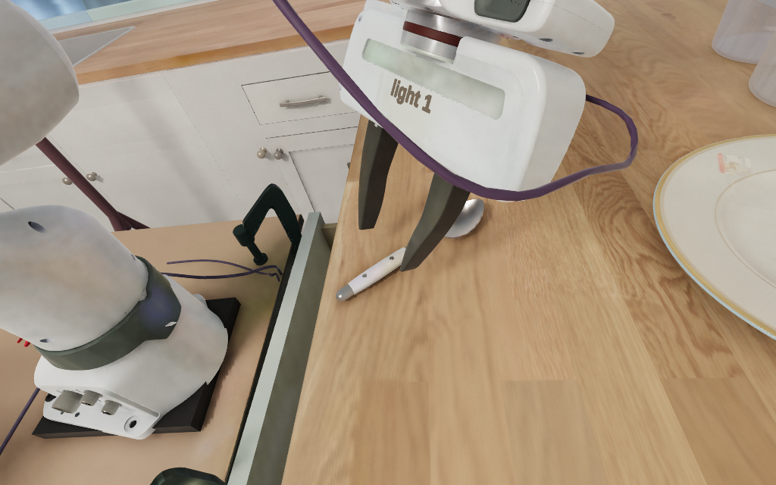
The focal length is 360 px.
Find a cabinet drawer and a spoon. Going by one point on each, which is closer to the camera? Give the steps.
Cabinet drawer: pixel (290, 94), depth: about 100.1 cm
Spoon: pixel (395, 259), depth: about 33.0 cm
Depths: 33.0 < 100.1
Closer to the camera: spoon
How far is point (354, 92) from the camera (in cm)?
10.7
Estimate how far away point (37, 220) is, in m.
0.293
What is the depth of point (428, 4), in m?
0.196
